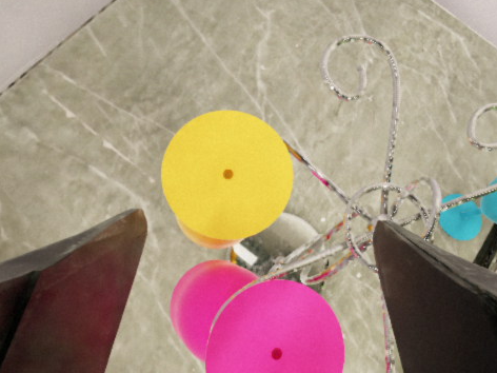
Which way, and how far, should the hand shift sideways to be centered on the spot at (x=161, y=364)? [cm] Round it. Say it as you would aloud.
left twelve centimetres
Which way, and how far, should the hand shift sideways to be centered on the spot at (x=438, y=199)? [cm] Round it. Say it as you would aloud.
right nine centimetres
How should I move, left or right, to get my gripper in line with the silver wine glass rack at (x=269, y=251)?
right
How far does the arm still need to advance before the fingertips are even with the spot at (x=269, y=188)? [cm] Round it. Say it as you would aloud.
six centimetres
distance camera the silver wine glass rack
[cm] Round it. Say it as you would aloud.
fifty-three centimetres
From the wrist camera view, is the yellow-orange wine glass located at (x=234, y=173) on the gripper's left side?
yes
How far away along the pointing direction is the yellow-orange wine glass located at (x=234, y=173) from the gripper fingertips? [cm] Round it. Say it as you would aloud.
six centimetres
